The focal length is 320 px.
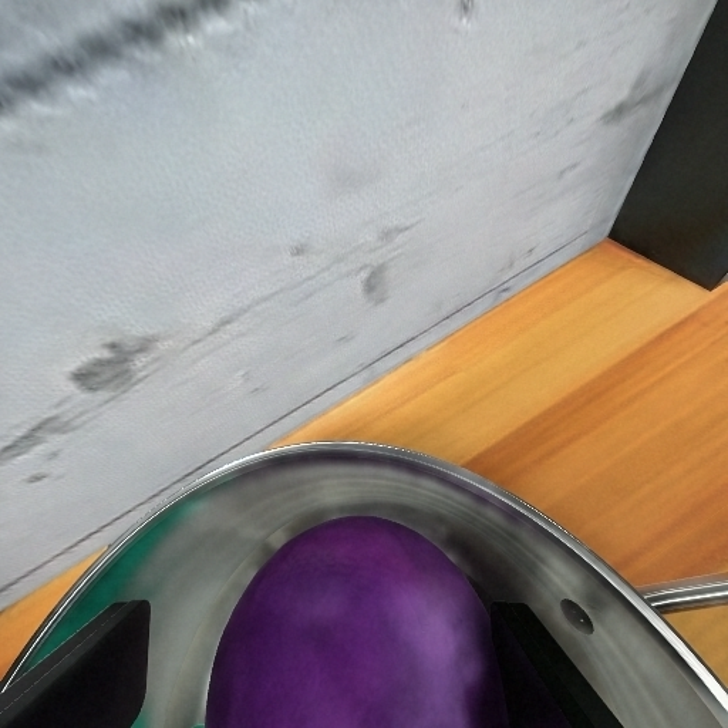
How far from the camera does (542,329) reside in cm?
14.0

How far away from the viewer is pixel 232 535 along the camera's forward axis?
0.094 metres

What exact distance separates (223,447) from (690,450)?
16.6cm

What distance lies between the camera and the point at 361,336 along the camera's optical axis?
11.9 cm

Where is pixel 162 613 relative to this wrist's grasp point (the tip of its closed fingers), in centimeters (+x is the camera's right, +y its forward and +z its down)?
(-4.6, 1.4, 0.7)

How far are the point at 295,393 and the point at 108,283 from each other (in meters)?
0.069

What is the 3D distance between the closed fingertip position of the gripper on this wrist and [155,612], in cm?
4.8

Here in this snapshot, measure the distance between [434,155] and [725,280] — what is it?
14.0 cm

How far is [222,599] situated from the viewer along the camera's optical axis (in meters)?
0.106

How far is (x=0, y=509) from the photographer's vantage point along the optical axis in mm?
95

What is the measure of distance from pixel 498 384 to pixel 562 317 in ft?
0.145

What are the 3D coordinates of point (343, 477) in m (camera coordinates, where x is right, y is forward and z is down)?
(-0.006, 0.085, 0.031)

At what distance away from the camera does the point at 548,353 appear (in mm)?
133

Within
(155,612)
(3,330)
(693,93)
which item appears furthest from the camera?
(693,93)

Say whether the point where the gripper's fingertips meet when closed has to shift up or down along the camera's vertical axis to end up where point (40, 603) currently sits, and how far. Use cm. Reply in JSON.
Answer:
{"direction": "down", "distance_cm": 3.7}

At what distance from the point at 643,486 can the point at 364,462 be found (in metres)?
0.097

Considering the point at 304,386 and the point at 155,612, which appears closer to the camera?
the point at 155,612

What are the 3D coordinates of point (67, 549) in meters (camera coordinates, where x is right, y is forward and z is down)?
(-0.117, 0.124, 0.073)

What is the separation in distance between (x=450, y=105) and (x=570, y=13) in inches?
1.36

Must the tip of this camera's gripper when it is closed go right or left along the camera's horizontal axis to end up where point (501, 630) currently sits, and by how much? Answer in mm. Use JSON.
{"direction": "right", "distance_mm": 36}

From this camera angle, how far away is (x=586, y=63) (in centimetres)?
8.5

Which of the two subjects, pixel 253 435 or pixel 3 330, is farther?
pixel 253 435

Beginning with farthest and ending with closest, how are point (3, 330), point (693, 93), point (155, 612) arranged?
point (693, 93) → point (155, 612) → point (3, 330)

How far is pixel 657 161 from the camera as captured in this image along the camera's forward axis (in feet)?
0.403

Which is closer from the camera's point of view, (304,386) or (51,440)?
(51,440)

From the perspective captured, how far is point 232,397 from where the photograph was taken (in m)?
0.109

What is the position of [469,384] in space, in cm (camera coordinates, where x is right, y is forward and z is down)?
(4.5, 13.4, 0.9)
